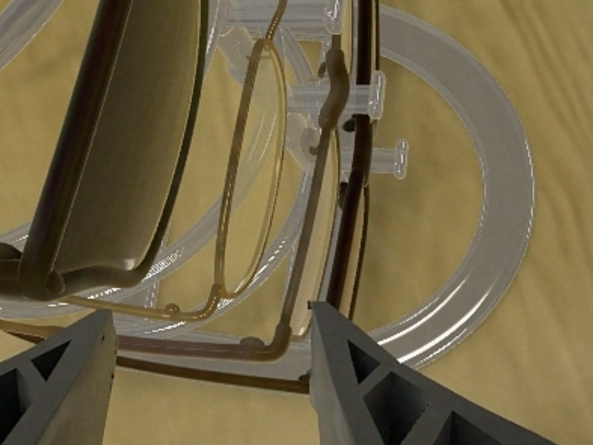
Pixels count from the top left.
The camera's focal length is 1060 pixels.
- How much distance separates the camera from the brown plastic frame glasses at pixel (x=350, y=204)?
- 30.8 centimeters
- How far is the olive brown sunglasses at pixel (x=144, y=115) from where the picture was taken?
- 14.9 centimeters
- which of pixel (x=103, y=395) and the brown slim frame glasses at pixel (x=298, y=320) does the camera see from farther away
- The brown slim frame glasses at pixel (x=298, y=320)
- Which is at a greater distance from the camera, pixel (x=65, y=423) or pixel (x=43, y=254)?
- Pixel (x=43, y=254)
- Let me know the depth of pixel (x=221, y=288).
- 20.0 centimeters
